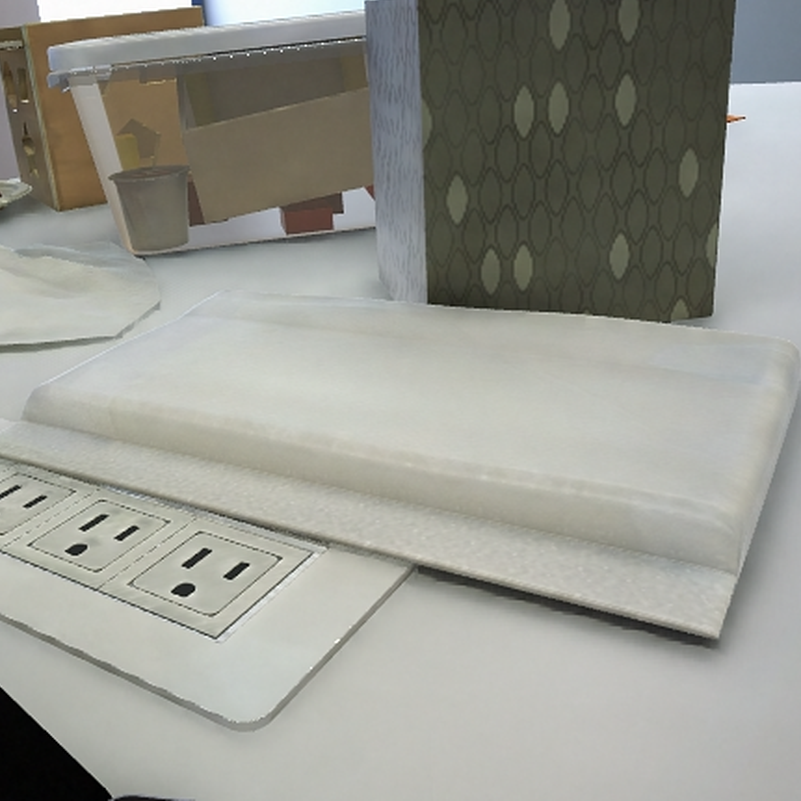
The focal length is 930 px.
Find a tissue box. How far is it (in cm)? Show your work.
Pixel: (608, 184)
Endpoints: (371, 156), (726, 138)
Apparent span = sqrt((726 - 371)^2 + (156 - 138)^2) = 355 px
True span: about 14.4 cm
Depth = focal length * true span / apparent span = 930 * 14.4 / 355 = 37.7 cm
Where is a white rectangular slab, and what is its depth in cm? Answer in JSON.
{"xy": [556, 448], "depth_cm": 24.1}
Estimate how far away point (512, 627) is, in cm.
20.1
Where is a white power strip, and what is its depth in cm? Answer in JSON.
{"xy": [39, 564], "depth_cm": 24.1}
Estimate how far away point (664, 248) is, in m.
0.354
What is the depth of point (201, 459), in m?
0.281
